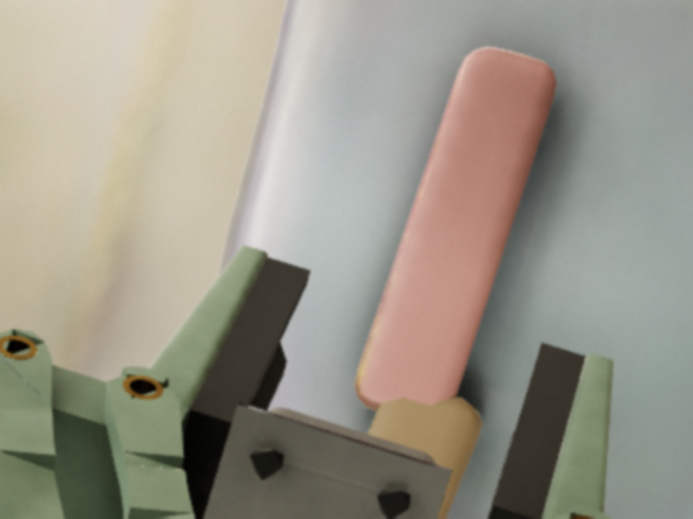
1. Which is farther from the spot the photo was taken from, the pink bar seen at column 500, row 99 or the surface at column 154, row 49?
I'd go with the surface at column 154, row 49.
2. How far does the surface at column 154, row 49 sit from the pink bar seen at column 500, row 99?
They're about 13.7 cm apart.
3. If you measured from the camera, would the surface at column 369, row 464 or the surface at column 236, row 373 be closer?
Should be the surface at column 369, row 464.
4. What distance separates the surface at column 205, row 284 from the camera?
Looks like 60.7 cm.
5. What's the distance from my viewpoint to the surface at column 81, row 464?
Maybe 40.1 cm.
